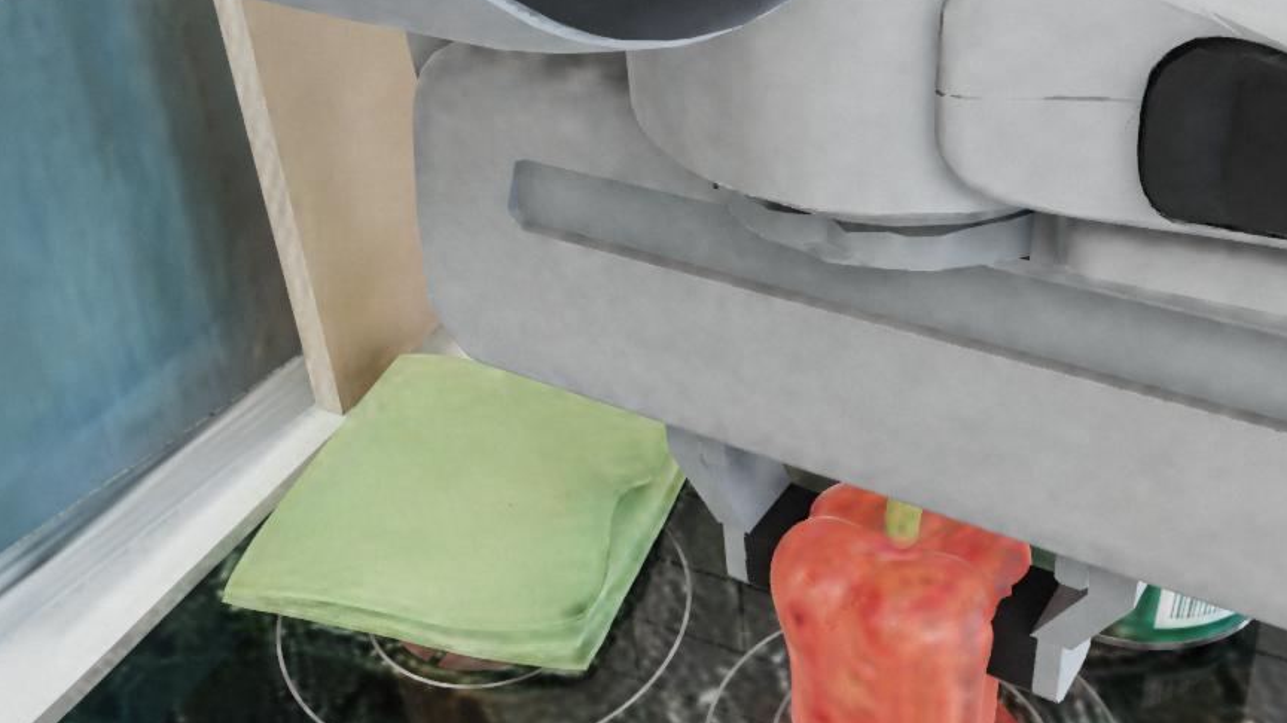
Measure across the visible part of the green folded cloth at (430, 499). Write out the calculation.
Real size ≈ 10.2 cm
Edges: (303, 472), (651, 547)
Size in the image = sqrt((651 - 303)^2 + (547 - 472)^2) = 356 px
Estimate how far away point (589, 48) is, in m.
0.113
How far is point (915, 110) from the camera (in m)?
0.184
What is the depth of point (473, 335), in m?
0.303
